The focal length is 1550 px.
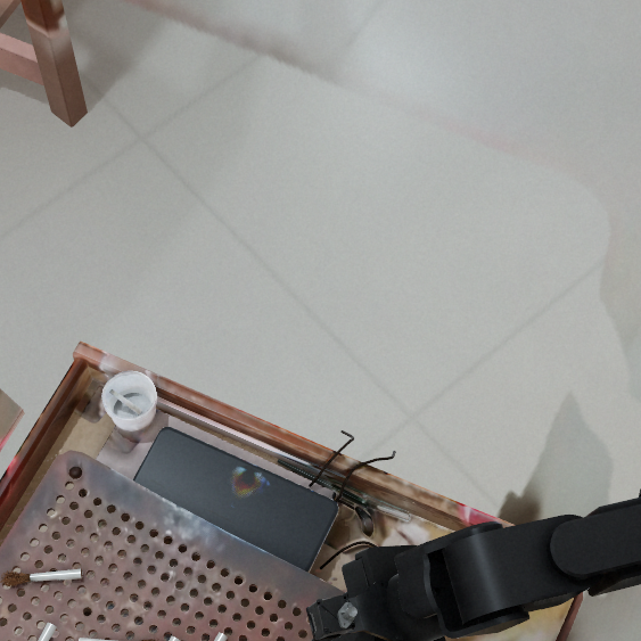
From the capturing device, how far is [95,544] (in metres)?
1.303

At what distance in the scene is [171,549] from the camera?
1300 millimetres

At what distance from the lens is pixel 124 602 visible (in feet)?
4.203

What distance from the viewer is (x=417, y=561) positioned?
113.3 cm

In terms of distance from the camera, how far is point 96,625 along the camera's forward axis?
1.273 meters

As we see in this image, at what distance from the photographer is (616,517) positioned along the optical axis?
1118 mm

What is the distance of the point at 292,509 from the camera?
1.336 metres

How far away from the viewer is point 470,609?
1.096m

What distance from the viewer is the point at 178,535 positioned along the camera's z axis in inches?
51.36

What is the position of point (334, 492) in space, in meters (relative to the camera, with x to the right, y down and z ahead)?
(0.012, 0.152, 1.364)
